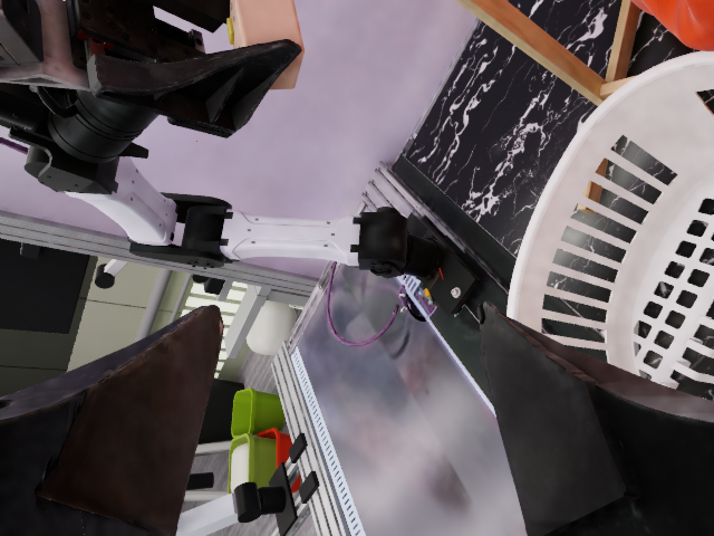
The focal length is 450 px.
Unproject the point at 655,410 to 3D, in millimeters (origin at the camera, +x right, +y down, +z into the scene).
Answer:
(46, 22, 69)

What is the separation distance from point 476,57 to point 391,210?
338 mm

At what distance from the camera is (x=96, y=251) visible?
82.5 cm

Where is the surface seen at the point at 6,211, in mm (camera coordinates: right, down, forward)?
(-586, -94, 746)

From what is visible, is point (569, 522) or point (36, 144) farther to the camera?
point (36, 144)

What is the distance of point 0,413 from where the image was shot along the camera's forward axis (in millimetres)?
68

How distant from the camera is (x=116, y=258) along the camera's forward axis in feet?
2.771

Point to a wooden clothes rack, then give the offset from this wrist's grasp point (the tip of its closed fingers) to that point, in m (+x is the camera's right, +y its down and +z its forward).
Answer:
(512, 28), offset (0.150, -0.238, 0.280)

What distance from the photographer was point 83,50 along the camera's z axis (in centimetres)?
27.9

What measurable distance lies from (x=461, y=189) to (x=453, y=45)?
1.048ft

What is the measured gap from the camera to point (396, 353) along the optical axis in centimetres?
77.3

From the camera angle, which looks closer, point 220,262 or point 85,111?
point 85,111

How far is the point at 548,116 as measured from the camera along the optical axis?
2.008 feet

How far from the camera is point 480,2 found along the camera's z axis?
15.61 inches

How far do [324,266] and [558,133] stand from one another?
60.3 cm

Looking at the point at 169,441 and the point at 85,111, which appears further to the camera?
the point at 85,111

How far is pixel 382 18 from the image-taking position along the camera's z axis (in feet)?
2.537

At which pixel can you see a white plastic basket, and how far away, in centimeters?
(650, 107), 36.5 centimeters

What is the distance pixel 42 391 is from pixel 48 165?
375 millimetres
